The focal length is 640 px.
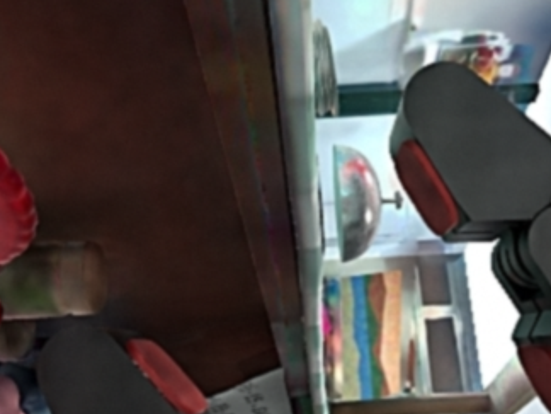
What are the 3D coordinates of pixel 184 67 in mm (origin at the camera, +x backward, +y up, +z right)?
(-278, 55, -36)

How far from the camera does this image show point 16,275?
372 mm

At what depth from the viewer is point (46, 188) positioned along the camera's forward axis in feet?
1.166

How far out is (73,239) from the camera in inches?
15.98

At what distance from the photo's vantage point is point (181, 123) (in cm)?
30.9

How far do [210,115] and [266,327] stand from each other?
29.2 cm

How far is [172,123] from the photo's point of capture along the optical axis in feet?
1.014

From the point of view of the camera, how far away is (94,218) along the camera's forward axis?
1.261ft

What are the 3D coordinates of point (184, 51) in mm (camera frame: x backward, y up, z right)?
(-270, 60, -35)

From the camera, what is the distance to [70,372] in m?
0.181

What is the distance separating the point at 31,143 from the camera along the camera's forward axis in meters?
0.322

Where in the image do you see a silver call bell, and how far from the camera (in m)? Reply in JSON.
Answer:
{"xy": [364, 222], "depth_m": 0.336}
